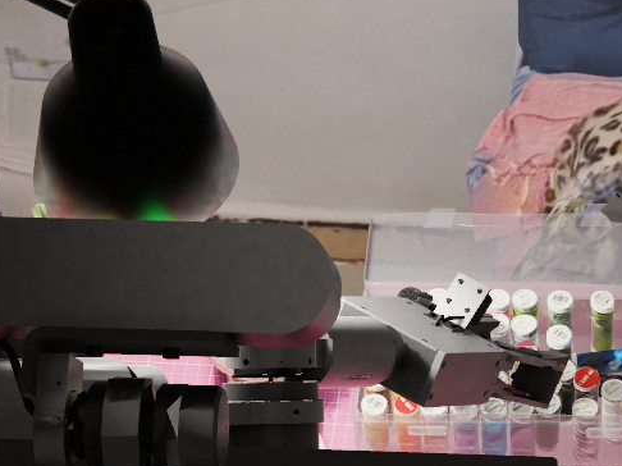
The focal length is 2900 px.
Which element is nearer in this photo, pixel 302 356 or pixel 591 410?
pixel 302 356

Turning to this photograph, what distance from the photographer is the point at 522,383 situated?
2040 millimetres

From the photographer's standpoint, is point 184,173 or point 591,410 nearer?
point 184,173

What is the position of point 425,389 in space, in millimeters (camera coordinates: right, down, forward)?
(76, 103, 1915)

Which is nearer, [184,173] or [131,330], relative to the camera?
[131,330]

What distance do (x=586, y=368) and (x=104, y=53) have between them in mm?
514

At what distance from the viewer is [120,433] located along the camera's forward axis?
1097 millimetres

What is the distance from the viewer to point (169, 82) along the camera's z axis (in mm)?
1806

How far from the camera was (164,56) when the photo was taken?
5.955 ft

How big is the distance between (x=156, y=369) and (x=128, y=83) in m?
0.177

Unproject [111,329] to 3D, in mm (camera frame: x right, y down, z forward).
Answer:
(-75, 37, 1100)

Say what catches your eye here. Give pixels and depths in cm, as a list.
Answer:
- green thread spool [600, 305]: 214.5 cm
- black desk lamp [133, 96]: 179.1 cm
- sage thread spool [563, 309]: 214.6 cm

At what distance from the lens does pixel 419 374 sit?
191.7cm

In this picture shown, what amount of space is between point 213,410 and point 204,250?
61mm

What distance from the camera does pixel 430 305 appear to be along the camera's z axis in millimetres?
2078

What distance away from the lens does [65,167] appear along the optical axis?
181.6cm

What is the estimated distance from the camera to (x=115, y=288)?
3.628ft

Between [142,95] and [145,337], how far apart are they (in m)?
0.708
